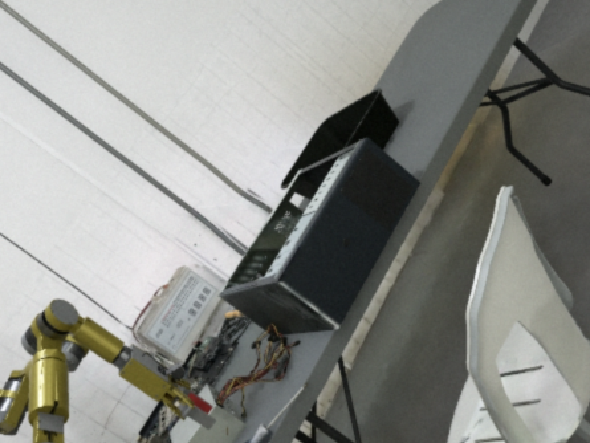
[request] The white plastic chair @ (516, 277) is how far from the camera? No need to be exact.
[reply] ~1.3 m
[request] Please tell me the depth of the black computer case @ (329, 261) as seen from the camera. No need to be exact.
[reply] ~1.7 m
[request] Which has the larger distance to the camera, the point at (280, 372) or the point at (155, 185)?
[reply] The point at (155, 185)
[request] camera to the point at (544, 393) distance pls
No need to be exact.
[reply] ~1.6 m
